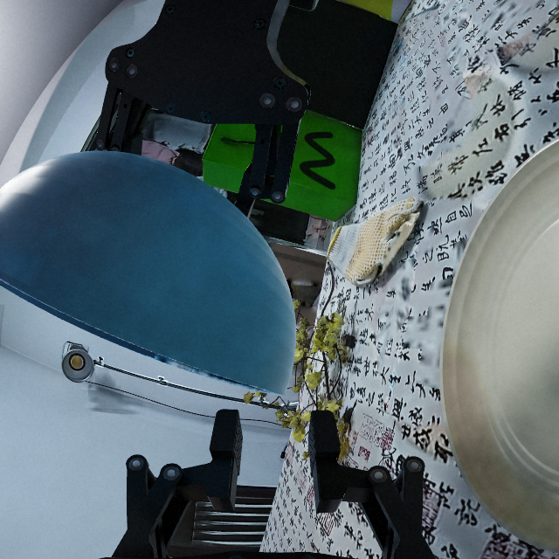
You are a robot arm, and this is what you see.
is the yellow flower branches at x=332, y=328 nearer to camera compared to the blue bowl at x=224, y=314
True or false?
false
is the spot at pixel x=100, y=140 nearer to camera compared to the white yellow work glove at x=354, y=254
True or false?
true
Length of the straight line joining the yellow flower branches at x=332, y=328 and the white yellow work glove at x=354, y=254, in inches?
4.6 inches or so.
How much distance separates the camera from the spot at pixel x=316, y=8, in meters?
I'd estimate 0.386 meters.
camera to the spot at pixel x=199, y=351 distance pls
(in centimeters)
About 5.8 centimeters from the camera.
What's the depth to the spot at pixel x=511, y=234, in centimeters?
I'd say 14.4 centimeters.
